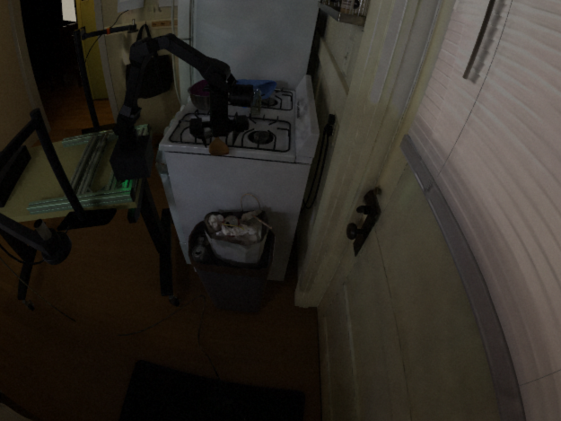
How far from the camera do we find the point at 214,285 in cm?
118.7

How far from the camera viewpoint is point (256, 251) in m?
1.026

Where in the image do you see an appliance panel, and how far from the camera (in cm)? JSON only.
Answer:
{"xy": [161, 171], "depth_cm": 102.0}

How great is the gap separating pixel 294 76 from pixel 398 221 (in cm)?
106.5

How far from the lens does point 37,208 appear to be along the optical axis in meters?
0.756

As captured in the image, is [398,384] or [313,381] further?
[313,381]

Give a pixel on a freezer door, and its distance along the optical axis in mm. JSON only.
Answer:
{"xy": [182, 4], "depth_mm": 1029}

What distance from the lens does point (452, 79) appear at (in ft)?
1.189

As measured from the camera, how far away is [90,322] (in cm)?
124.0

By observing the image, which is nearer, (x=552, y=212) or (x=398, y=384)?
(x=552, y=212)

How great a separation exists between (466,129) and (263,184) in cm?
76.9

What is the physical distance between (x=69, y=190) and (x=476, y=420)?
113.1 cm

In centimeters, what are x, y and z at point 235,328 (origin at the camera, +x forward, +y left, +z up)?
(136.7, 25.2, -65.1)

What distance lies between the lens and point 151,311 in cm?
136.5

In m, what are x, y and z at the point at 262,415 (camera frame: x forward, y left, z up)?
(1.053, 0.104, -1.007)

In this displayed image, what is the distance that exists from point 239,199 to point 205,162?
217mm

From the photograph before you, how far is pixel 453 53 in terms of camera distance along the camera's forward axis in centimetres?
34.8

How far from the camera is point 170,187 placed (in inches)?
41.58

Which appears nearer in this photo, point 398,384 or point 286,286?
point 398,384
